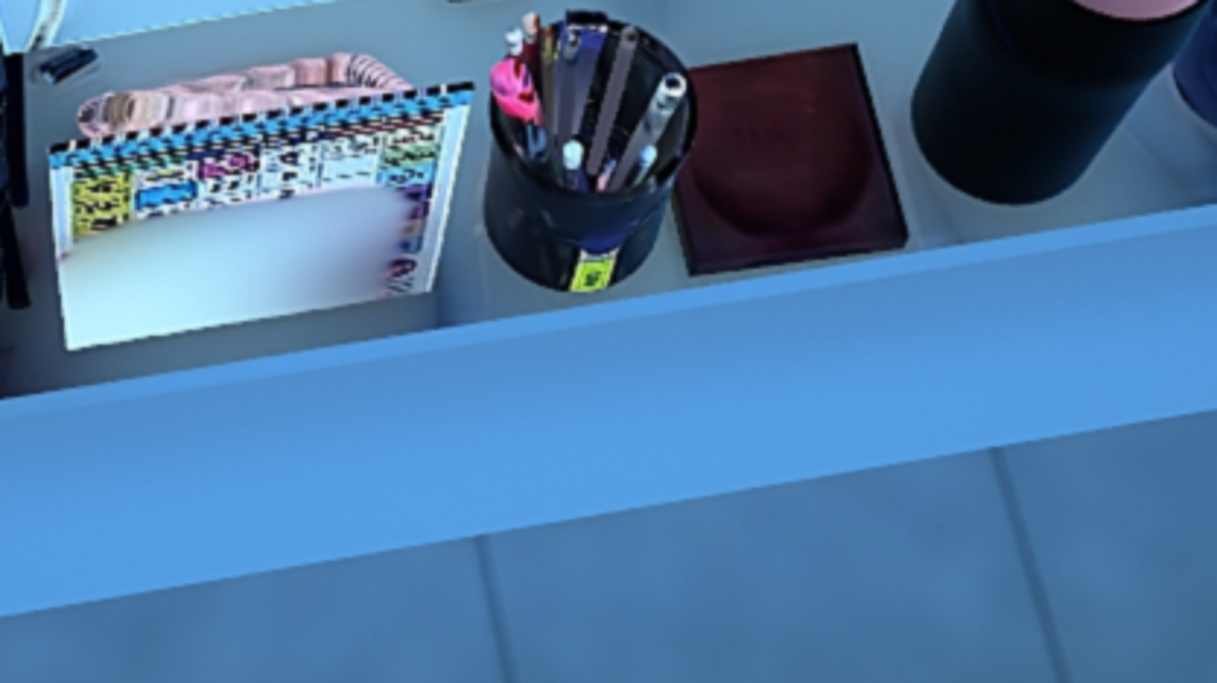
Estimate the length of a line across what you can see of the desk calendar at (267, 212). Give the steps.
Physical span ≈ 16.2 cm
Opposite edges: (55, 247), (452, 183)
Span in pixels = sqrt((452 - 55)^2 + (247 - 183)^2) = 402 px
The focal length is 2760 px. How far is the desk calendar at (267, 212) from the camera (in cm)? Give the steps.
Distance = focal length * physical span / span in pixels = 2760 * 16.2 / 402 = 111.2 cm
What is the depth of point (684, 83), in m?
1.17
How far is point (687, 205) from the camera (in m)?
1.25
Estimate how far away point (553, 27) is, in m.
1.19
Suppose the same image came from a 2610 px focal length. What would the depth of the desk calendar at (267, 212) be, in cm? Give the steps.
Distance = focal length * physical span / span in pixels = 2610 * 16.2 / 402 = 105.2 cm
